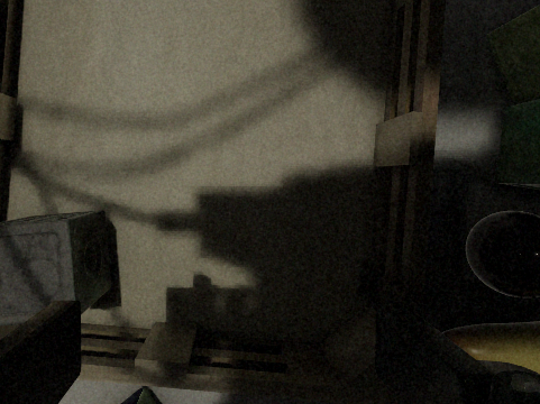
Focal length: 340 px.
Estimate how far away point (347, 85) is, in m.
0.232
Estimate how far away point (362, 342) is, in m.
0.203
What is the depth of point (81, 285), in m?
0.193
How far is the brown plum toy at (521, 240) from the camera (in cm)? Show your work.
True size ≈ 5.1 cm
Endpoints: (521, 210), (521, 297)
Size in pixels = 297 − 210 = 87 px
Distance = focal length × true size / size in pixels = 340 × 5.1 / 87 = 19.9 cm
